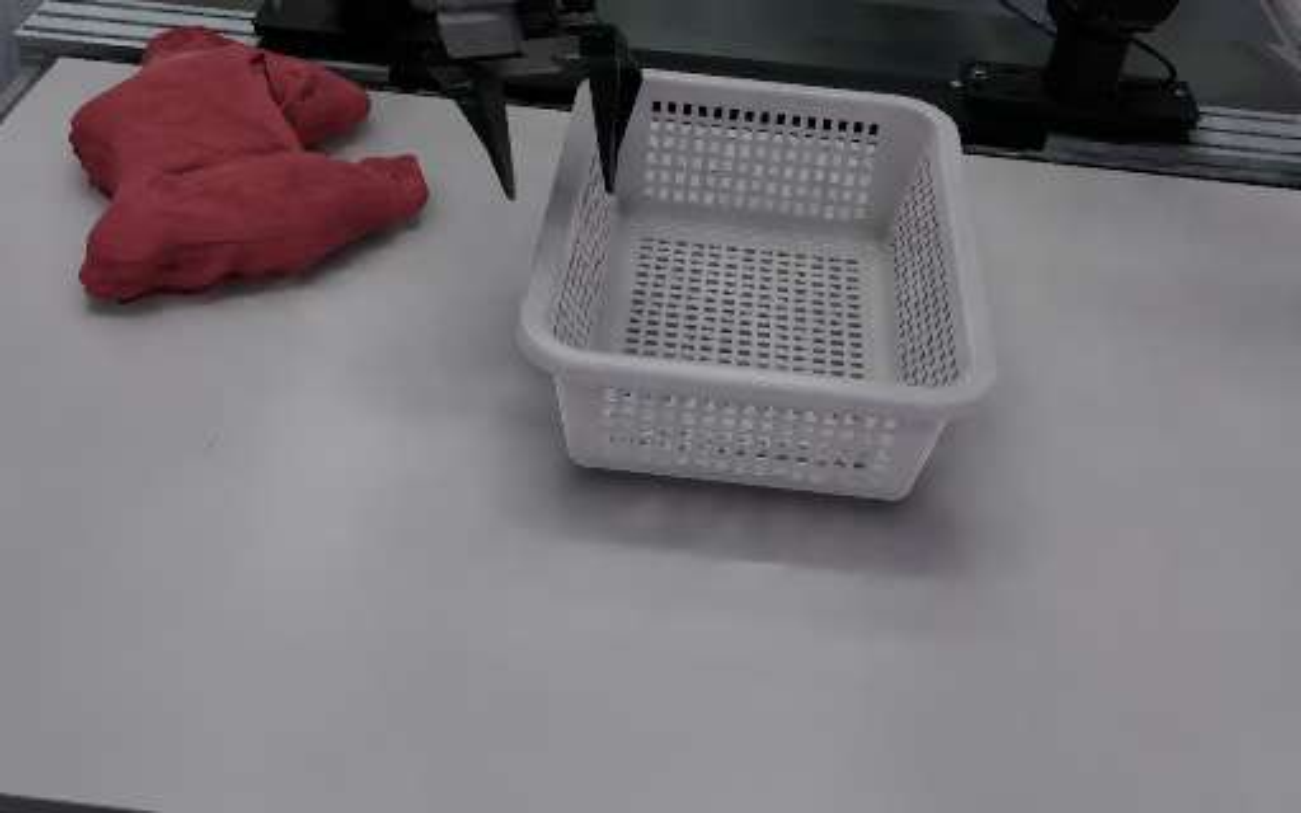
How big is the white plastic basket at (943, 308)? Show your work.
True size ~ 26.8 cm
Opposite edges: (534, 258), (988, 308)
Apparent size = sqrt((988 - 534)**2 + (308 - 258)**2) = 457 px
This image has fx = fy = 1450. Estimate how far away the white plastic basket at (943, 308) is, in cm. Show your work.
Depth = focal length * true size / apparent size = 1450 * 26.8 / 457 = 85.0 cm
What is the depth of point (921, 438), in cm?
81.9
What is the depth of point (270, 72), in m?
1.100
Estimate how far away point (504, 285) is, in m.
1.019
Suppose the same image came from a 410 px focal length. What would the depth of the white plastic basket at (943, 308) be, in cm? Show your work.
Depth = focal length * true size / apparent size = 410 * 26.8 / 457 = 24.0 cm
